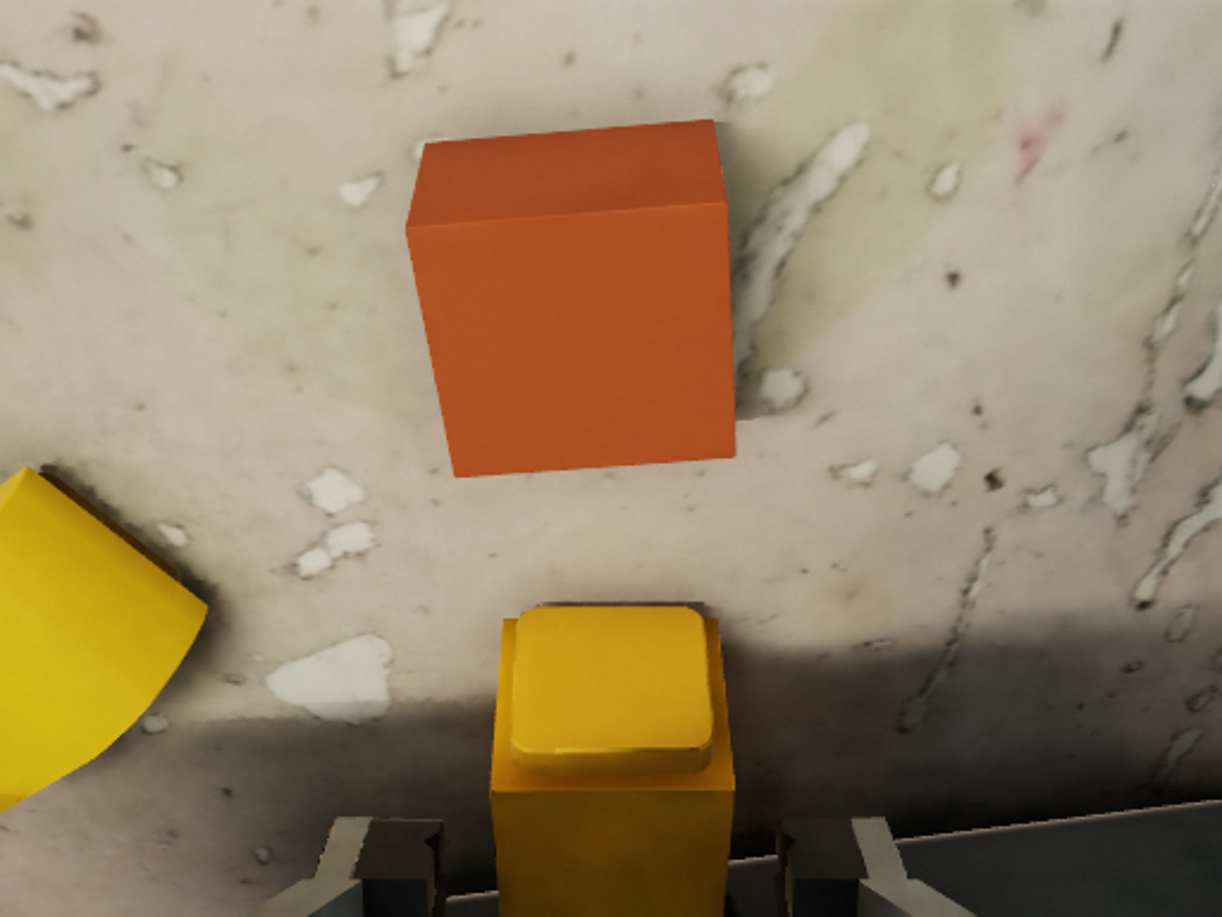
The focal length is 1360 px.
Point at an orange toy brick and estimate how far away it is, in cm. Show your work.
Position in the image: (612, 230)
Endpoints: (560, 131), (585, 467)
Apparent size = sqrt((585 - 560)^2 + (467 - 131)^2) = 337 px
Physical size: about 3.6 cm
Depth = focal length * physical size / apparent size = 1360 * 3.6 / 337 = 14.5 cm
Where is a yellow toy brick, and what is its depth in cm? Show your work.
Position in the image: (619, 779)
Endpoints: (491, 761), (732, 761)
Apparent size = 732 - 491 = 241 px
Physical size: about 3.2 cm
Depth = focal length * physical size / apparent size = 1360 * 3.2 / 241 = 18.1 cm
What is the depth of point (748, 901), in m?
0.214
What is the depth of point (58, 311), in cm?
16.6
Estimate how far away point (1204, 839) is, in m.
0.207
